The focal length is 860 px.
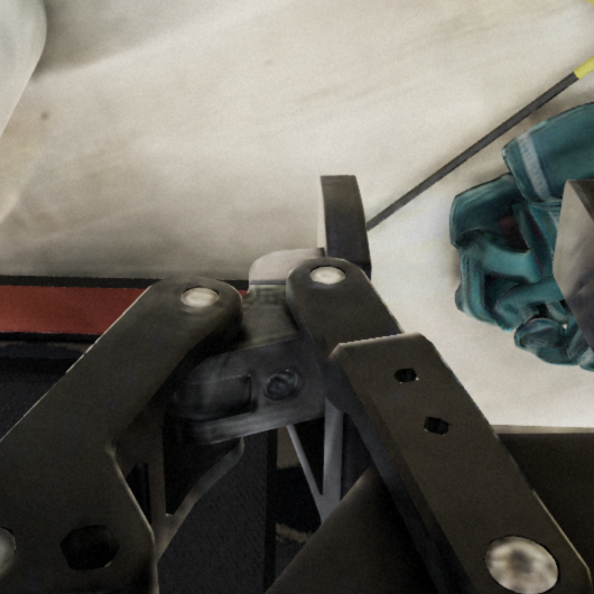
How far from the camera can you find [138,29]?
41.6 centimetres

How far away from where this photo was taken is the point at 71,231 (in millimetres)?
506

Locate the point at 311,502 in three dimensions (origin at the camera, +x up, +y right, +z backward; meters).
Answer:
(-0.090, 0.006, -0.399)

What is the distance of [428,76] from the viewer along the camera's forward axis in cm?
43.6

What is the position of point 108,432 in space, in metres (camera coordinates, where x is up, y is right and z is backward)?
(-0.014, -0.021, -0.096)

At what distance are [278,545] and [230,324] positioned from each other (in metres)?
0.286

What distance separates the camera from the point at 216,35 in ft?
1.374

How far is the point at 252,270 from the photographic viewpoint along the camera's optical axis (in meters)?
0.137

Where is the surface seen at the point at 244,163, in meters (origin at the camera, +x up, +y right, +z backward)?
(0.074, -0.029, -0.473)

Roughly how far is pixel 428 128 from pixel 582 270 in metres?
0.317

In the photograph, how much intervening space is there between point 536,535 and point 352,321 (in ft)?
0.137

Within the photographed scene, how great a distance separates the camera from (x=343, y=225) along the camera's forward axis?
14.2cm

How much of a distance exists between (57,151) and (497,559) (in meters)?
0.430

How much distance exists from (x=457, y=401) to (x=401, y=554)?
17 mm

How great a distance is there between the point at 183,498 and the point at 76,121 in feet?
1.213

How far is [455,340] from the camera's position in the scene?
1.870ft

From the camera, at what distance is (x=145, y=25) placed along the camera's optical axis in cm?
41.5

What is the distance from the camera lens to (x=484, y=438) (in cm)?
8.9
